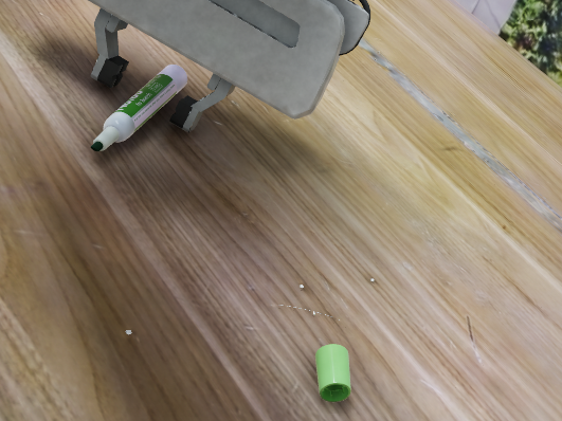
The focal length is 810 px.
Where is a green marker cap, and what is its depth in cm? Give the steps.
Pixel: (334, 362)
Edge pixels: (331, 344), (335, 401)
Apparent span = √((335 - 331)² + (401 - 344)²) = 57 px
Actual span ≈ 2.9 cm
Depth = focal length · actual span / apparent span = 810 · 2.9 / 57 = 41.2 cm
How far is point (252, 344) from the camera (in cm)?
41.3
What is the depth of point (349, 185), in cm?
57.1
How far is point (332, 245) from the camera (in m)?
0.507
